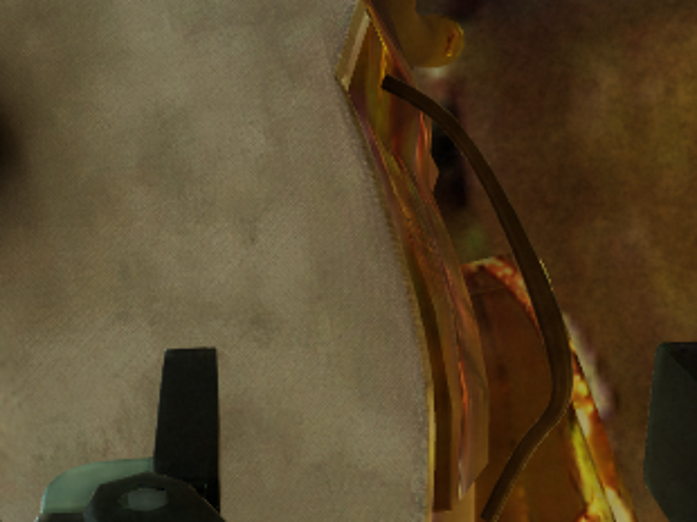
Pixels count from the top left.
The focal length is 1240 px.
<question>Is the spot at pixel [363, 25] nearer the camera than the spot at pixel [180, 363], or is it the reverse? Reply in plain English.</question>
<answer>In this photo, of the spot at pixel [363, 25] and the spot at pixel [180, 363], the one closer to the camera is the spot at pixel [180, 363].</answer>
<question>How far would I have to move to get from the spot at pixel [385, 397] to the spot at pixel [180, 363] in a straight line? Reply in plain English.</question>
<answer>A string stretched from the spot at pixel [385, 397] to the spot at pixel [180, 363] would measure 0.117 m.</answer>
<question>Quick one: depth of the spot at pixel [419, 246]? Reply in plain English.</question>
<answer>The spot at pixel [419, 246] lies at roughly 0.328 m from the camera.</answer>
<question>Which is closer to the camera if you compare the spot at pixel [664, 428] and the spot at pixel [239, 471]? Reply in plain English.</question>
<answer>Between the spot at pixel [239, 471] and the spot at pixel [664, 428], the nearer to the camera turns out to be the spot at pixel [664, 428].</answer>
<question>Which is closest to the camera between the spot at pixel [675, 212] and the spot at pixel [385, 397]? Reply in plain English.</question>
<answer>In the comparison between the spot at pixel [675, 212] and the spot at pixel [385, 397], the closer to the camera is the spot at pixel [385, 397].</answer>
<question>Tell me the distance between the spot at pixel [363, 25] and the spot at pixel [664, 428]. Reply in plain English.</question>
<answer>Measured in 3D, the distance from the spot at pixel [363, 25] to the spot at pixel [664, 428] is 0.148 m.</answer>
